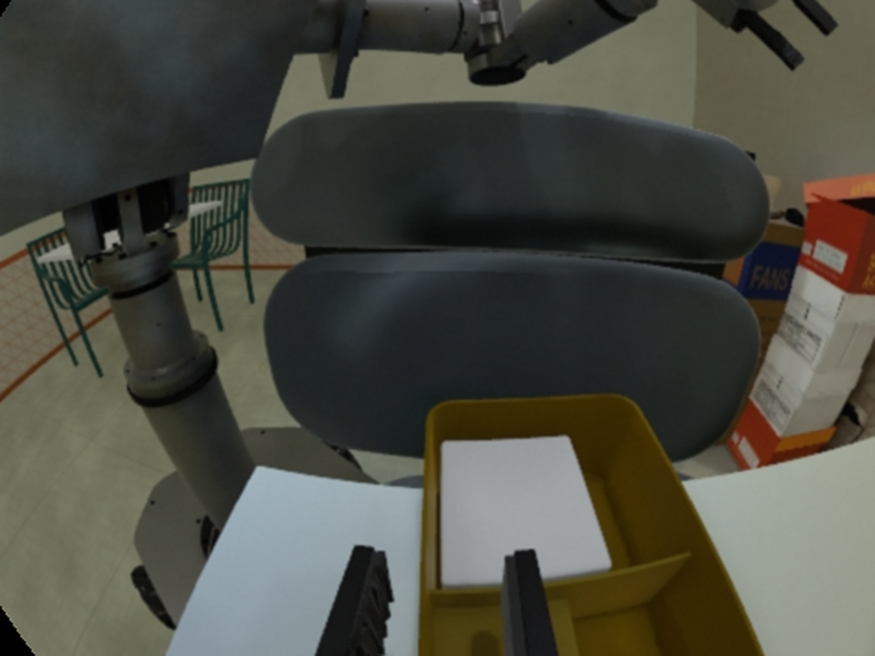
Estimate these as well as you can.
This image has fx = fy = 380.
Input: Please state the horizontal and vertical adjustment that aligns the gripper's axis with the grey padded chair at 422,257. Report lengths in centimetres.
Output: 5.5 cm left and 6.2 cm up.
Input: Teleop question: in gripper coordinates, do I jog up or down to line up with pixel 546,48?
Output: Up.
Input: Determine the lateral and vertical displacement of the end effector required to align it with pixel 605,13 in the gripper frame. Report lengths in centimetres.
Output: 11.8 cm right and 29.0 cm up.
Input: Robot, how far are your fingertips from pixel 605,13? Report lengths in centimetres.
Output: 37.1 cm.
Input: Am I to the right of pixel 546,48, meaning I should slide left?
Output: No.
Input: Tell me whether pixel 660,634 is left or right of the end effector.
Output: Right.
